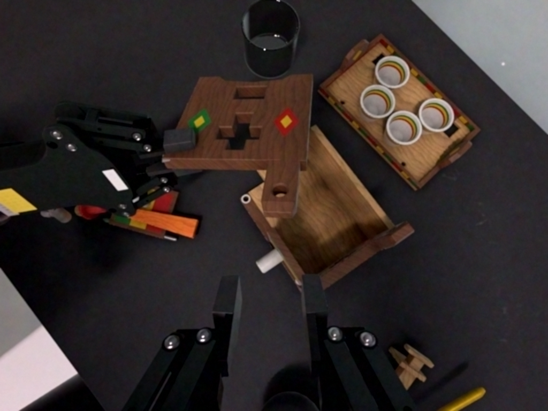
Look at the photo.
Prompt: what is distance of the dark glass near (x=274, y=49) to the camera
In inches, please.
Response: 13 inches

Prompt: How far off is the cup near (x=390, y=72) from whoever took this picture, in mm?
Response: 366 millimetres

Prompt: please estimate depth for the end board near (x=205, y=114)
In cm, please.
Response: 23 centimetres

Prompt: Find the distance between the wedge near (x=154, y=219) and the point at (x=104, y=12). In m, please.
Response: 0.28 metres

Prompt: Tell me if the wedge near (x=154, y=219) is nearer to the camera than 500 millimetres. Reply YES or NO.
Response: YES

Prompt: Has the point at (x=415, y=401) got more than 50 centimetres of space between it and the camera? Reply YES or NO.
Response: NO

